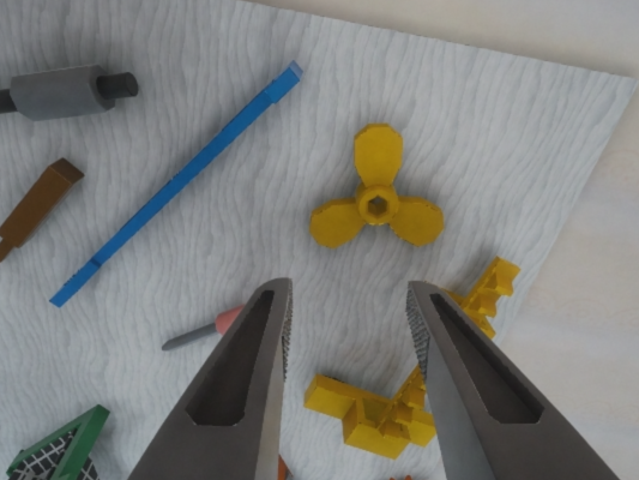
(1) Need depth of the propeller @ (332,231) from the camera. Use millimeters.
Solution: 199 millimeters.
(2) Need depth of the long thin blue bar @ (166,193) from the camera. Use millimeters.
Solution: 195 millimeters.
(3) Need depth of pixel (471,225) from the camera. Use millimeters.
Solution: 207 millimeters.
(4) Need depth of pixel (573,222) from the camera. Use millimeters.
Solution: 209 millimeters.
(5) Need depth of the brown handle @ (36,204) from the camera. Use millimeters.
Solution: 195 millimeters.
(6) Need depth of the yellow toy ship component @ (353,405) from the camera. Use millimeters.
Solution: 243 millimeters.
